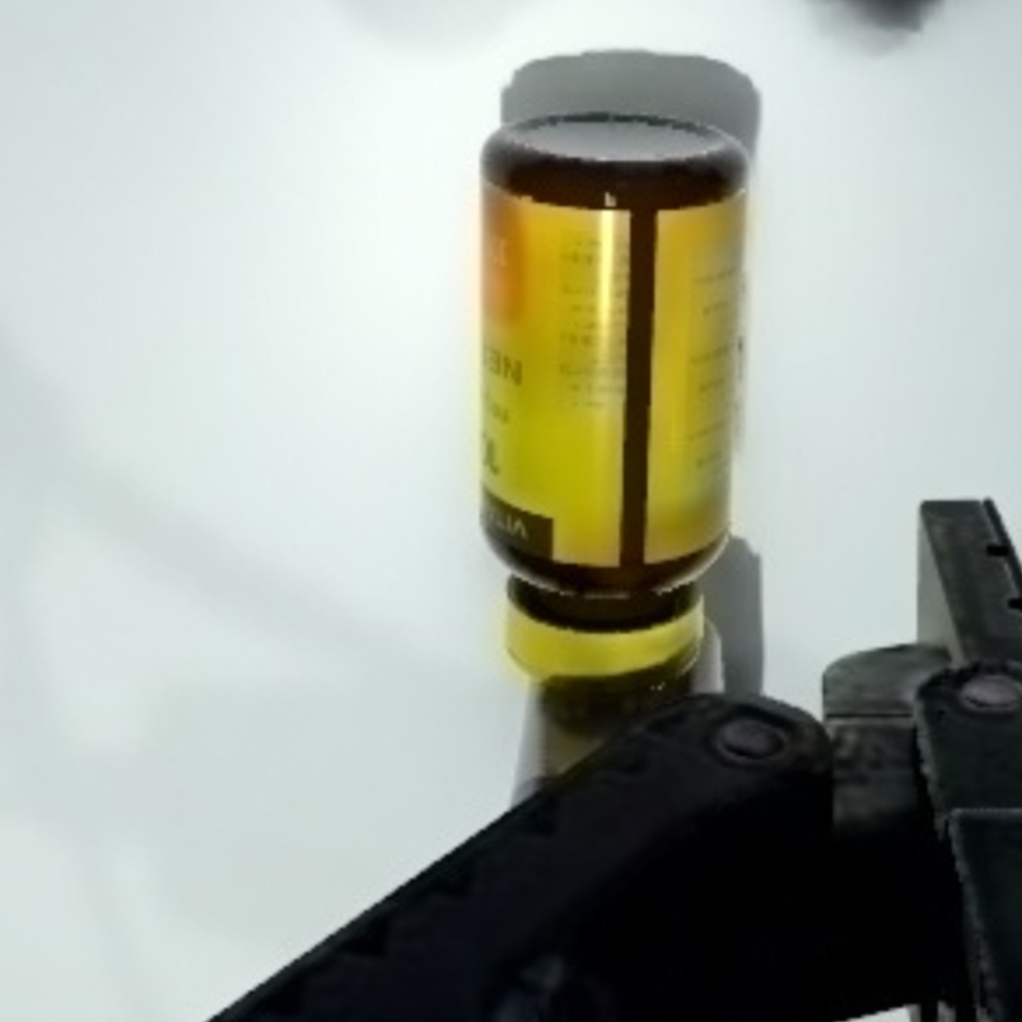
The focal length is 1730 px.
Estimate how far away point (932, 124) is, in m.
0.347
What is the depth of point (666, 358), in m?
0.312
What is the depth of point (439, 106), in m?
0.342
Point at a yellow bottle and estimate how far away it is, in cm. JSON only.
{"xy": [561, 274], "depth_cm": 30.5}
